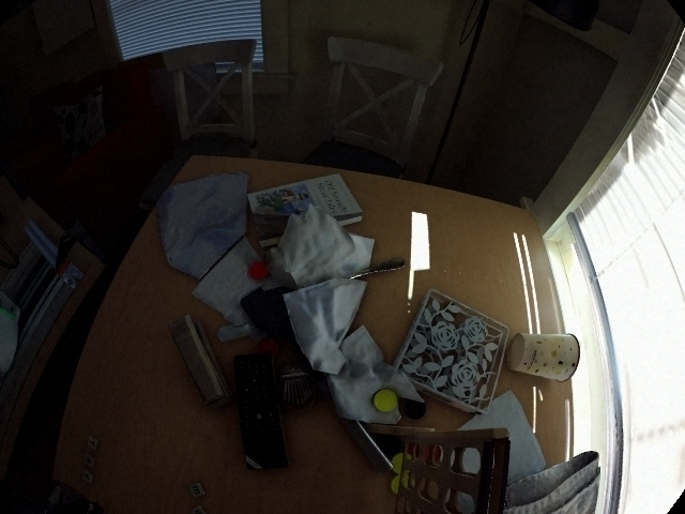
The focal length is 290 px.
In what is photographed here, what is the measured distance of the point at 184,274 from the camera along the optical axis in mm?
451

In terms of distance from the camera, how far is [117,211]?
101.5cm

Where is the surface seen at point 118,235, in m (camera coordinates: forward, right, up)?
(1.063, -1.068, 0.104)

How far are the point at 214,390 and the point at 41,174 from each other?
1.707m

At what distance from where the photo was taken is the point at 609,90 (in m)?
0.335

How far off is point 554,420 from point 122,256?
6.204 ft

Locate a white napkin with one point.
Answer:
(218, 292)

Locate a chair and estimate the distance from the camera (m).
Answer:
[211,145], 1.067 m

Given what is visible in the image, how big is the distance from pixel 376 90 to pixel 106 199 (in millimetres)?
1279

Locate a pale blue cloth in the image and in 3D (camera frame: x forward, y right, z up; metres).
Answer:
(194, 240), at (0.488, -0.280, 0.031)

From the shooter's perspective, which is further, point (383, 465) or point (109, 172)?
point (109, 172)

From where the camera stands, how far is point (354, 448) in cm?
32.6

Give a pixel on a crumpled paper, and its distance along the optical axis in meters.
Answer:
[361,369], 0.364 meters

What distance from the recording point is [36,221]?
1.562 feet

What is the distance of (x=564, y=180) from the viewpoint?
0.530 metres

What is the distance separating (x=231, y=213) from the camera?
0.530 m

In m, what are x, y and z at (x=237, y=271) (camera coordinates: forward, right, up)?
(0.462, -0.179, -0.025)

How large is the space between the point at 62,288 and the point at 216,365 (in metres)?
0.378

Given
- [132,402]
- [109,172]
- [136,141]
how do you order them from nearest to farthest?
[132,402] → [109,172] → [136,141]

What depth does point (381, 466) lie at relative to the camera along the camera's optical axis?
11.64 inches

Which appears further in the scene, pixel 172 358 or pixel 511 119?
pixel 511 119
